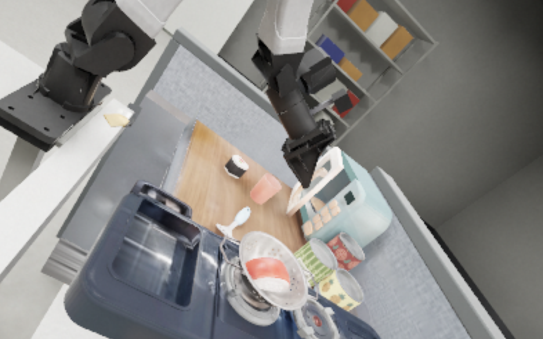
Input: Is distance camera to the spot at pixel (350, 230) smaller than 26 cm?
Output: No
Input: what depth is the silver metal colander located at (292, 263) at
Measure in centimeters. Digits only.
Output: 39.9
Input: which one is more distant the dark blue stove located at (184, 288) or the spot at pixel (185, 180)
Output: spot at pixel (185, 180)
